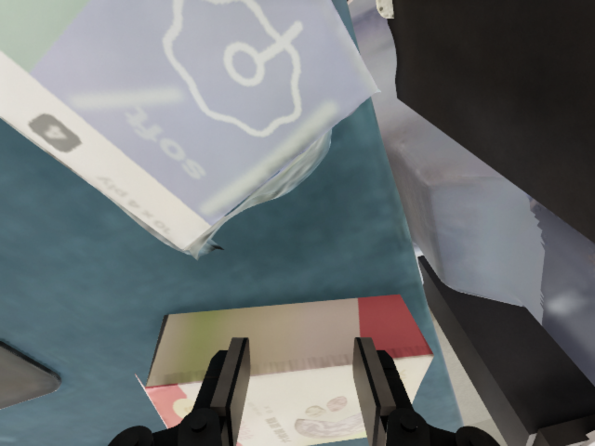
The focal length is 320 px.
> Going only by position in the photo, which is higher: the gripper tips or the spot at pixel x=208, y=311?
The spot at pixel x=208, y=311 is higher in the photo.
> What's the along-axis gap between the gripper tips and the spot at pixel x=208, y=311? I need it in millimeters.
The remaining forward travel before the fingers are even with the spot at pixel x=208, y=311 is 54 mm.
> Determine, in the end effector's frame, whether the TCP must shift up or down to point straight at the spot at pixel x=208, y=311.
For pointing at the spot at pixel x=208, y=311, the required vertical shift in the tool frame is down.
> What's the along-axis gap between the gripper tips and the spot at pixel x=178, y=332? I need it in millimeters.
The remaining forward travel before the fingers are even with the spot at pixel x=178, y=332 is 40 mm.
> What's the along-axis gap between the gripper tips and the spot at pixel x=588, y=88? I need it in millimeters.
The remaining forward travel before the fingers are even with the spot at pixel x=588, y=88 is 80 mm.
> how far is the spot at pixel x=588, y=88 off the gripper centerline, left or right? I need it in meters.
To line the gripper up with the spot at pixel x=588, y=88, it needs to move 0.161 m right.
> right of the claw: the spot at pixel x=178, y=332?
No
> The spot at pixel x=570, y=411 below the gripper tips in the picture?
Yes.
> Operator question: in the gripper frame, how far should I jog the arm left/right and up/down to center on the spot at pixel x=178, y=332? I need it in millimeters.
To center the spot at pixel x=178, y=332 on the tool axis, the gripper moves 70 mm left and 16 mm down.
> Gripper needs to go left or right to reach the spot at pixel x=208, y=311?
Relative to the end effector, the spot at pixel x=208, y=311 falls on the left.
